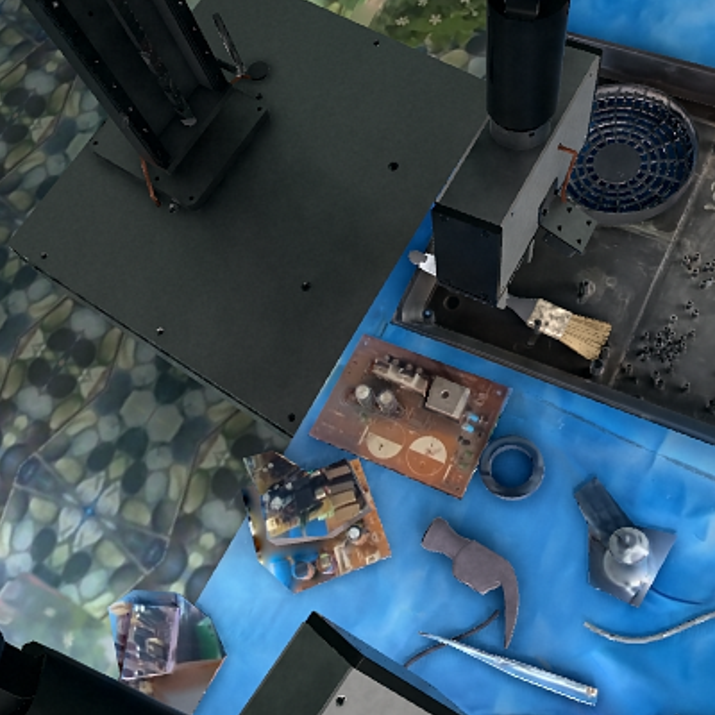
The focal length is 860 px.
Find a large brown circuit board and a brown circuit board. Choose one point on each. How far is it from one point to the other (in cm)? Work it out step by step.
Large brown circuit board: at (363, 417), depth ≈ 71.7 cm
Brown circuit board: at (279, 506), depth ≈ 67.4 cm
Difference across the image ≈ 9.6 cm
Depth difference = 71.7 - 67.4 = 4.3 cm
Straight-line distance = sqrt(difference across the image^2 + depth difference^2) = sqrt(9.6^2 + 4.3^2) = 10.5 cm
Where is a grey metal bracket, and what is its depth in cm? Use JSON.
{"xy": [617, 571], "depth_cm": 64.2}
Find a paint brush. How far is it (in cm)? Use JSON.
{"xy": [592, 336], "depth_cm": 67.9}
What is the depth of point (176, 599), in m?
0.700
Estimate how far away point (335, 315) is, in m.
1.015
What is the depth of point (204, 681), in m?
0.675
